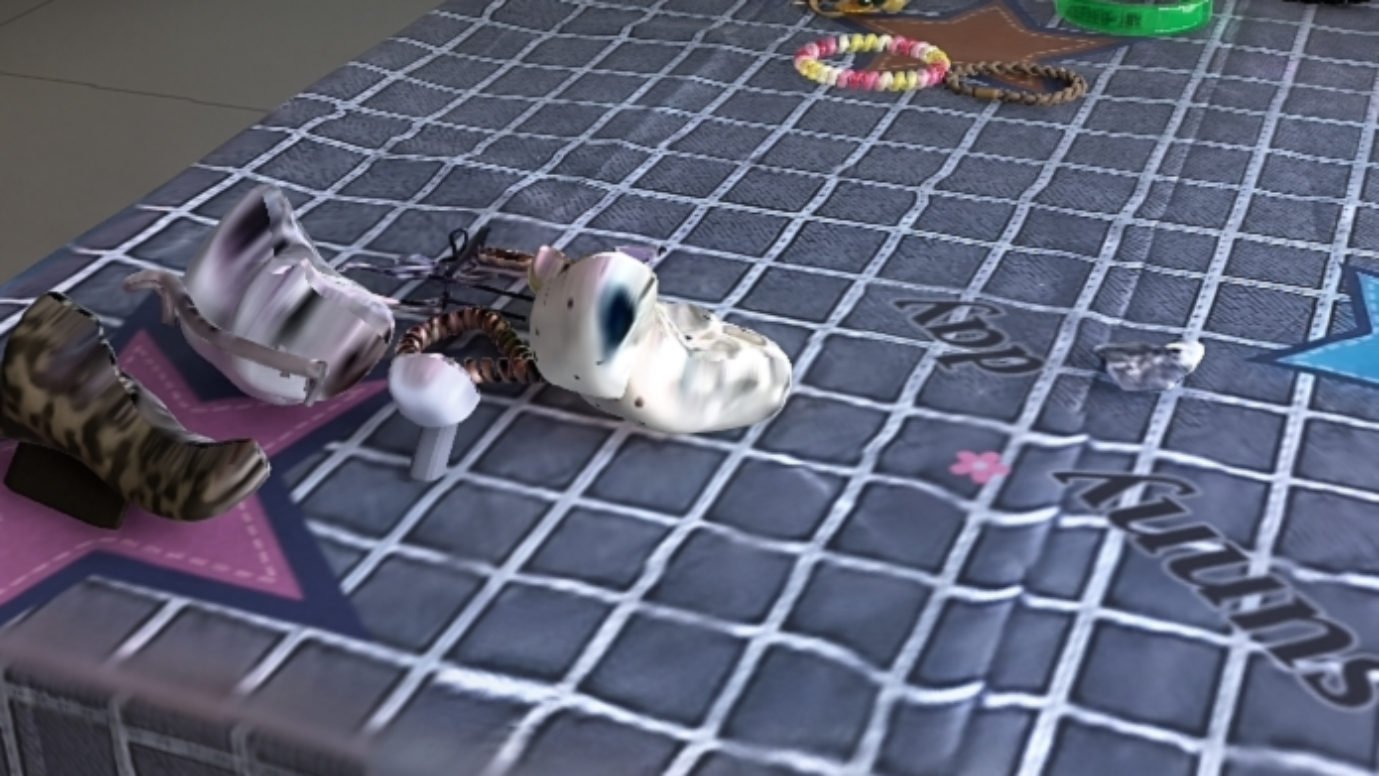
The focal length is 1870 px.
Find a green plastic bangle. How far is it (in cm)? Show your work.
Location: (1197, 10)
Edge pixels: (1056, 0), (1211, 0)
Apparent size = 1211 - 1056 = 155 px
Physical size: about 7.6 cm
Distance = focal length * physical size / apparent size = 1870 * 7.6 / 155 = 91.7 cm
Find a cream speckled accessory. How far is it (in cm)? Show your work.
Location: (715, 372)
Edge pixels: (537, 292), (773, 416)
Apparent size = sqrt((773 - 537)^2 + (416 - 292)^2) = 267 px
Physical size: about 8.7 cm
Distance = focal length * physical size / apparent size = 1870 * 8.7 / 267 = 60.9 cm
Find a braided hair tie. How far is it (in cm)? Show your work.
Location: (1020, 68)
Edge pixels: (944, 74), (1085, 91)
Apparent size = sqrt((1085 - 944)^2 + (91 - 74)^2) = 142 px
Physical size: about 6.6 cm
Distance = focal length * physical size / apparent size = 1870 * 6.6 / 142 = 86.9 cm
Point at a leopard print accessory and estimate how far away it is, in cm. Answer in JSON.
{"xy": [92, 461], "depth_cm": 55.6}
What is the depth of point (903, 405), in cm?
61.7
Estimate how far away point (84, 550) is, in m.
0.553
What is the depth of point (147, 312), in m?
0.695
